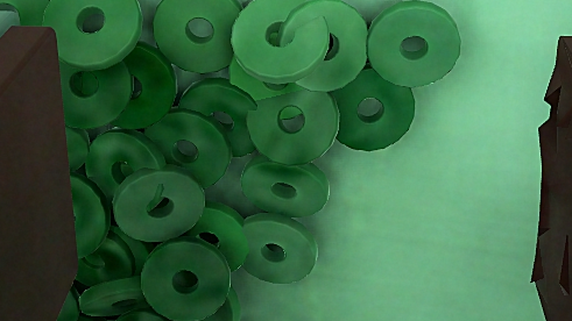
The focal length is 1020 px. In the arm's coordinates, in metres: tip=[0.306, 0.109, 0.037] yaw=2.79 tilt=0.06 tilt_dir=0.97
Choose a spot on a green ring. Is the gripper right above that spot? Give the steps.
Green ring: pixel (206, 55)
Spot straight below the gripper: (314, 23)
Gap right in the picture: about -0.011 m
Gap up in the picture: about -0.005 m
Picture right, in the arm's axes = (cos(yaw), sin(yaw)) = (cos(2.79), sin(2.79)) = (-0.939, 0.344)
Picture up, in the arm's axes = (-sin(yaw), cos(yaw)) = (-0.344, -0.939)
Move = gap right * picture right + gap up * picture up = -0.011 * (-0.939, 0.344) + (-0.005) * (-0.344, -0.939) = (0.012, 0.001) m
Goal = tip + move = (0.306, 0.109) + (0.012, 0.001) = (0.318, 0.110) m
Distance to move = sqrt(0.012^2 + 0.001^2) = 0.012 m
Lined up (within 0.02 m)? 0.012 < 0.02, so yes
